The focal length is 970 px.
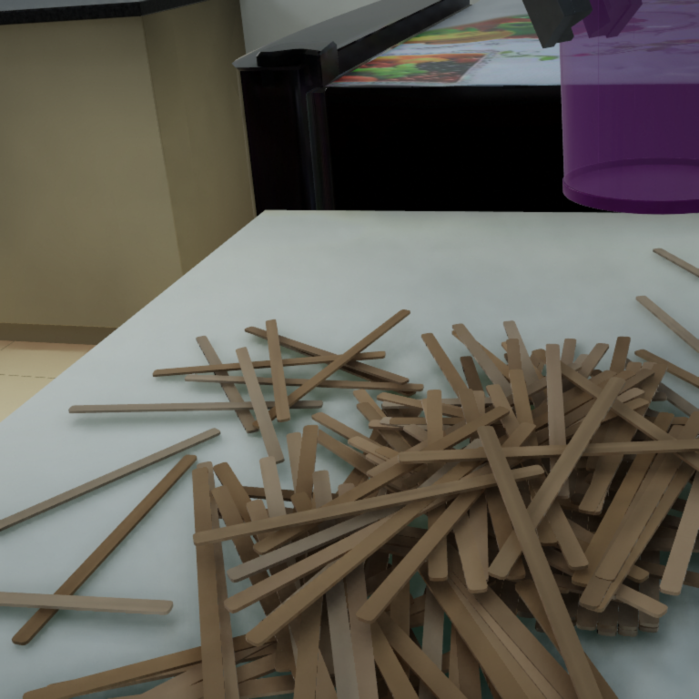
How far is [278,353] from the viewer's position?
43.8 cm

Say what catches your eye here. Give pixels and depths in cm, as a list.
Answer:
- wooden stick [87,572]: 30.8 cm

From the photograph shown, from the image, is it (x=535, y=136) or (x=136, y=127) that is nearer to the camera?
(x=535, y=136)

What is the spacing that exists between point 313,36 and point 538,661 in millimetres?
701

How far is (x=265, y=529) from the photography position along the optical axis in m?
0.282

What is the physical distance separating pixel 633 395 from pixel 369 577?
126 mm

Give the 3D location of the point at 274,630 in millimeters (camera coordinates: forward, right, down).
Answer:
(246, -19, 71)

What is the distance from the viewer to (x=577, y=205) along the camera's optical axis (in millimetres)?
681

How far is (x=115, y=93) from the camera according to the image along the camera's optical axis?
7.241 feet

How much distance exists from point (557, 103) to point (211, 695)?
0.515 metres

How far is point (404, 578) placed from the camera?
0.261 m

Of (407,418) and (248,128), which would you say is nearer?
(407,418)

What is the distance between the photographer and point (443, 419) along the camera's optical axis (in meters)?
0.364

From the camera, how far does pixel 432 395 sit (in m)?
0.356

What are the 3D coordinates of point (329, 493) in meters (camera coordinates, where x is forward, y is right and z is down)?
(0.303, -0.006, 0.045)

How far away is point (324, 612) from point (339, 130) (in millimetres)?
508

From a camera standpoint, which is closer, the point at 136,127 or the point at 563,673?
the point at 563,673

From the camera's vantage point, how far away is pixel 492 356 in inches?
16.05
